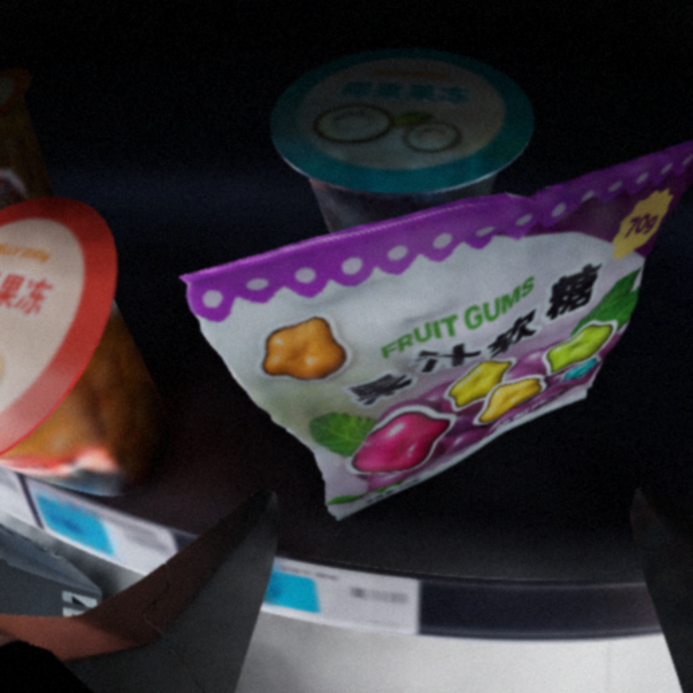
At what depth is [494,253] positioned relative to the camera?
7.8cm

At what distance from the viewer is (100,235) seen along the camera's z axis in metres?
0.131

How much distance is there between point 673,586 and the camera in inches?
3.29

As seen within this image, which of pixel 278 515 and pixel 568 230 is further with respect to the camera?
pixel 278 515

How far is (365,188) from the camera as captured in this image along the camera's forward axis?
0.421 feet

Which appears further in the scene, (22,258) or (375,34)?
(375,34)

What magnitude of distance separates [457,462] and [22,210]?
0.171m

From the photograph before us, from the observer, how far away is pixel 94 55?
39.2 centimetres

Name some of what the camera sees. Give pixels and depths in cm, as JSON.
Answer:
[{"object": "purple candy packet", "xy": [449, 367], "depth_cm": 10.6}, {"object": "orange jelly cup", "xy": [32, 353], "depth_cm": 11.1}]

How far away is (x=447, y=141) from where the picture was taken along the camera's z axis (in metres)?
0.135

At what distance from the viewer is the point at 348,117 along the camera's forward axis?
14.6 centimetres

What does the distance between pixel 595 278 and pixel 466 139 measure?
0.063 m

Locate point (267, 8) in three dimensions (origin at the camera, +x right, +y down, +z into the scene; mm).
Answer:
(-71, -253, 328)

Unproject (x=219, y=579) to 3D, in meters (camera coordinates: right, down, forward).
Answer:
(-0.026, 0.046, 0.091)

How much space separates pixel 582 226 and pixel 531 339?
0.106 ft

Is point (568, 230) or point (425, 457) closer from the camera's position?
point (568, 230)

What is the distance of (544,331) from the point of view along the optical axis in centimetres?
10.6

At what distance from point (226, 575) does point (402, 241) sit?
73mm
